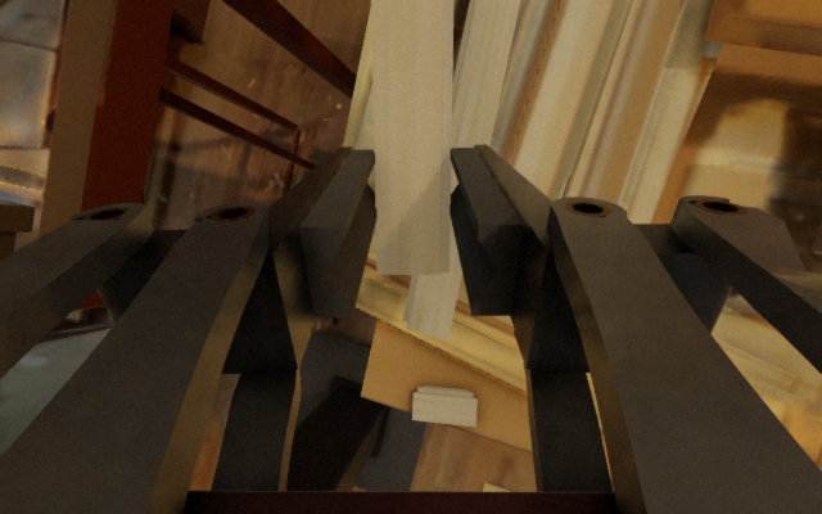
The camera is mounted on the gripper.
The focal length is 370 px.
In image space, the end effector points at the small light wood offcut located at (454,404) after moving down.
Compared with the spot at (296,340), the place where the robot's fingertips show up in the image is higher.
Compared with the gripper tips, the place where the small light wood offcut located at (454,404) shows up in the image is lower.
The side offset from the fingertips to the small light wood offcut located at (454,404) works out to 3.0 centimetres right.
